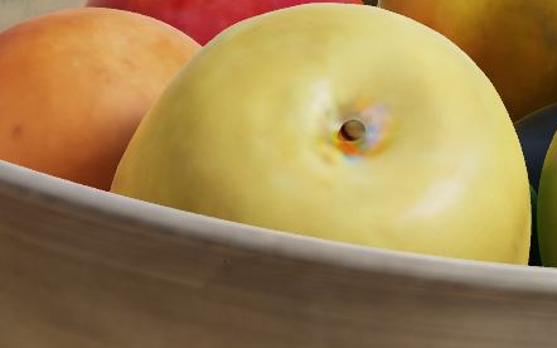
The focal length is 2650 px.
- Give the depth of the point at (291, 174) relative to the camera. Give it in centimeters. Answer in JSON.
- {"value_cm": 44.5}
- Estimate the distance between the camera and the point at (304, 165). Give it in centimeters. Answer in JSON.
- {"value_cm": 44.6}
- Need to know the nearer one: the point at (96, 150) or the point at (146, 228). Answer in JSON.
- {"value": "point at (146, 228)"}
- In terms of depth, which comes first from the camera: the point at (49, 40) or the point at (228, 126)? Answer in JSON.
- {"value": "point at (228, 126)"}
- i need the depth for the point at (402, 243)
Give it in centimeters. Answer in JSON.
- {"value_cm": 44.2}
